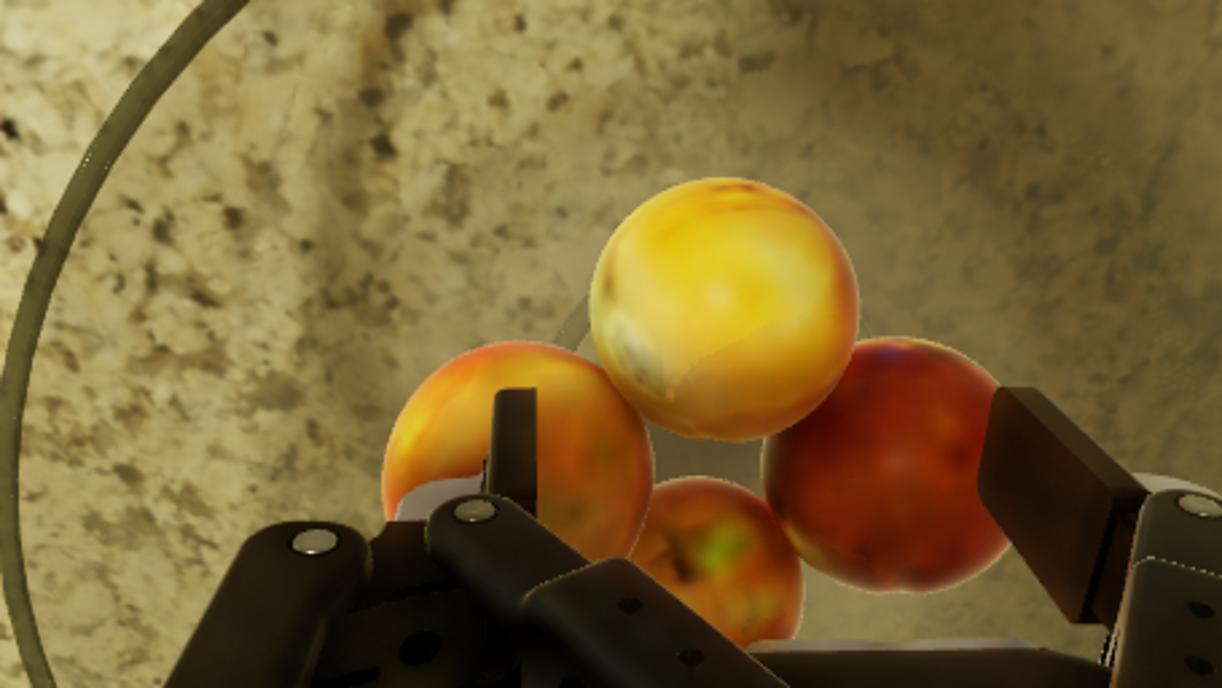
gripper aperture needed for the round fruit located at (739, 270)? Approx. 0.057 metres
